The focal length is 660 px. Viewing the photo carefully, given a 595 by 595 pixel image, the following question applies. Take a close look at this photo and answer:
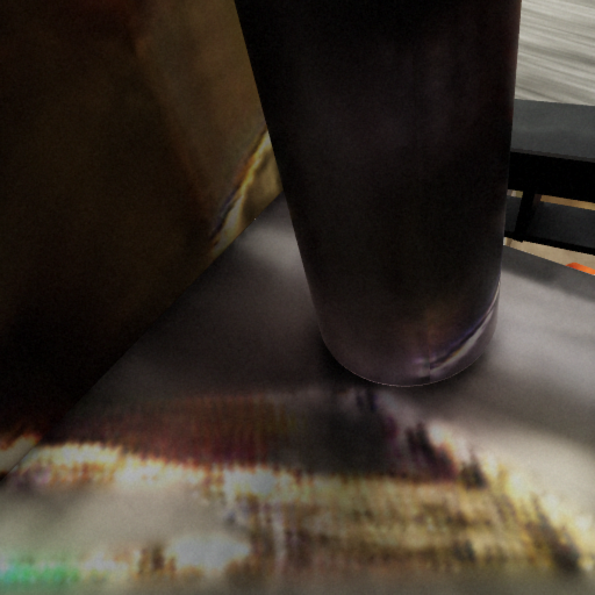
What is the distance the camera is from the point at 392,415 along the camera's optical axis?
242 millimetres

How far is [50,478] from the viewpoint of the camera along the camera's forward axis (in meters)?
0.252

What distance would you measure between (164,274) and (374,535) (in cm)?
14.0

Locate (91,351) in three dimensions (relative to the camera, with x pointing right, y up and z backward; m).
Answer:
(-0.084, -0.022, -0.267)

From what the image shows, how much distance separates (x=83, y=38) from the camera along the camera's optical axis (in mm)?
214

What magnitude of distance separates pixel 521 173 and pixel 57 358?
22.4 cm

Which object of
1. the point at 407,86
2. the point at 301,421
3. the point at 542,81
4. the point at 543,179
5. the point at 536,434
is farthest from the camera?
the point at 542,81

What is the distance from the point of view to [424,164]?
168mm

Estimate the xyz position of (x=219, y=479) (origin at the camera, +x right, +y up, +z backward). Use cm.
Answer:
(-2.8, -6.6, -23.9)

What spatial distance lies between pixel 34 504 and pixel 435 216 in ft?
0.592

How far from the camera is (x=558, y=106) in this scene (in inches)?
12.57

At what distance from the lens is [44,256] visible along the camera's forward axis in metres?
0.232

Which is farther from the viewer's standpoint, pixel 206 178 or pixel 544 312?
pixel 206 178

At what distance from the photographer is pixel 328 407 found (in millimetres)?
249

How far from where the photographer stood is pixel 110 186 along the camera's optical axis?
0.245 meters

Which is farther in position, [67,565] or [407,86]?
[67,565]

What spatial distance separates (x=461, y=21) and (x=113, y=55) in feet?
0.428

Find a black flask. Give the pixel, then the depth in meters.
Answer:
(403, 187), 0.173 meters
